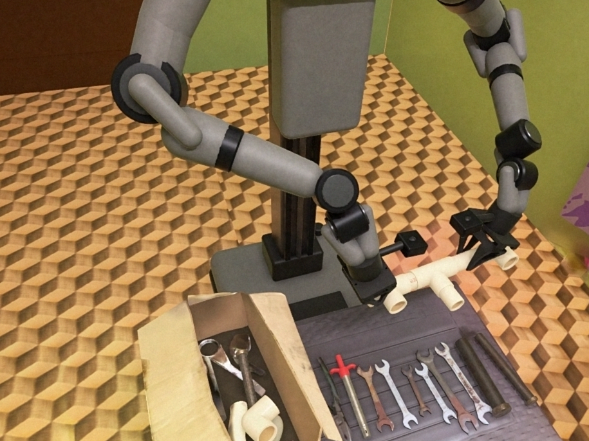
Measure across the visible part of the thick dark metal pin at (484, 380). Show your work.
Actual size: about 17.6 cm
Edge pixels: (460, 338), (504, 415)
Apparent size = sqrt((504 - 460)^2 + (415 - 338)^2) = 89 px
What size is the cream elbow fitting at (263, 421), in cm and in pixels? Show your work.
Actual size: about 6.1 cm
Edge pixels: (249, 435), (277, 408)
Apparent size = sqrt((277 - 249)^2 + (435 - 408)^2) = 39 px
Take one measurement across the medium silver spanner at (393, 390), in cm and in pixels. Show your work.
Actual size: about 12.2 cm
Edge pixels: (382, 367), (409, 421)
Apparent size = sqrt((409 - 382)^2 + (421 - 367)^2) = 60 px
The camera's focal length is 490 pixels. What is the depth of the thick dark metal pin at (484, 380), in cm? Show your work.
Distance from the camera = focal length * actual size / apparent size = 490 * 17.6 / 89 = 96.9 cm
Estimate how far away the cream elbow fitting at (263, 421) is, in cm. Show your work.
Distance from the camera = focal length * actual size / apparent size = 490 * 6.1 / 39 = 76.6 cm
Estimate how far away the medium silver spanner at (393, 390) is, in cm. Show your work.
Distance from the camera = focal length * actual size / apparent size = 490 * 12.2 / 60 = 99.6 cm
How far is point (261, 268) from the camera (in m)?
1.496
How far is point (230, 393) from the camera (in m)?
0.879
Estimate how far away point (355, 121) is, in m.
0.991
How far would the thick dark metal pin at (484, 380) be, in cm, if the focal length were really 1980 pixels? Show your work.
Distance from the camera = focal length * actual size / apparent size = 1980 * 17.6 / 89 = 391.6 cm
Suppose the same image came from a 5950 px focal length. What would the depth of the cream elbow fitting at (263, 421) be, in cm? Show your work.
Distance from the camera = focal length * actual size / apparent size = 5950 * 6.1 / 39 = 930.6 cm
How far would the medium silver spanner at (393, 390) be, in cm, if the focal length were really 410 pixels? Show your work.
Distance from the camera = focal length * actual size / apparent size = 410 * 12.2 / 60 = 83.4 cm
